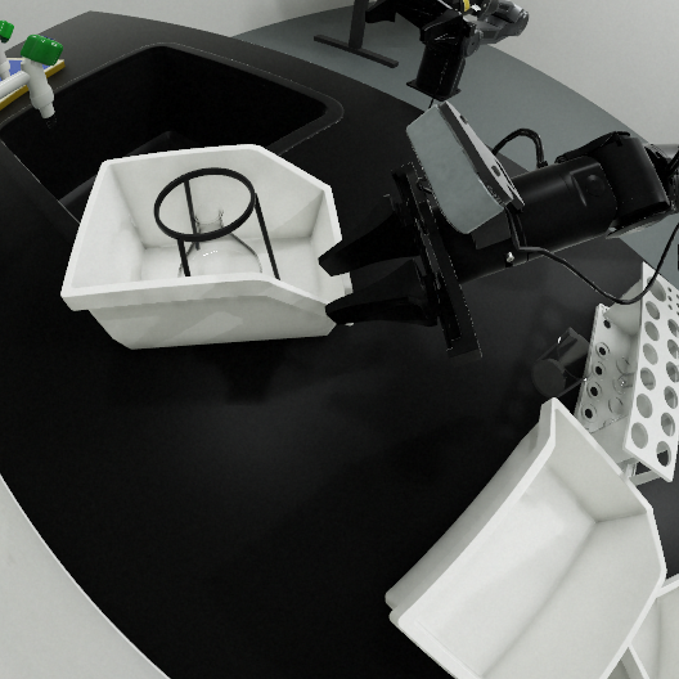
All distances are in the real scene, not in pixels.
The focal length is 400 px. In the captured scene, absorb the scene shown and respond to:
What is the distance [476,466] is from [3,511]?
0.414 m

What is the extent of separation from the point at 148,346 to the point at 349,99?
0.523m

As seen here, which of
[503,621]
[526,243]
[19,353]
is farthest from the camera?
[19,353]

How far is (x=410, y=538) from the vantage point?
303 millimetres

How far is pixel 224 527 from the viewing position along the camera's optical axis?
289 mm

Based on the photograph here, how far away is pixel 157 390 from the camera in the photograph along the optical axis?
0.334 metres

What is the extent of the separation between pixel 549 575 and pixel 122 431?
1.332 ft

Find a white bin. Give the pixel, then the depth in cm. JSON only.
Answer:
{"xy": [486, 598], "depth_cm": 27.9}

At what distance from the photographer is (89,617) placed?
8.43 inches

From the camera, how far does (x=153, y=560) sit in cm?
26.6

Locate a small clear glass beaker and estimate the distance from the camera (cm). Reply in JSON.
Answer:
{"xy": [570, 351], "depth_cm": 37.3}

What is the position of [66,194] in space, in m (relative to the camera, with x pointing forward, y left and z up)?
(0.743, 0.628, 0.337)

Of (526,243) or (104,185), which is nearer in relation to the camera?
(526,243)

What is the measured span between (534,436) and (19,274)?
56.4 centimetres

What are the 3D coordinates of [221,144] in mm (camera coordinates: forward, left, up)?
(819, 263, 444)

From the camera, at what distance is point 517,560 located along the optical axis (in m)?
0.298

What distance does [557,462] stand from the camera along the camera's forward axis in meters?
0.329

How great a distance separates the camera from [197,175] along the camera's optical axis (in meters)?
0.299

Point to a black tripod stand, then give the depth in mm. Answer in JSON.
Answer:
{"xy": [234, 175], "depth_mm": 298}

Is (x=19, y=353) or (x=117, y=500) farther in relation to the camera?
(x=19, y=353)
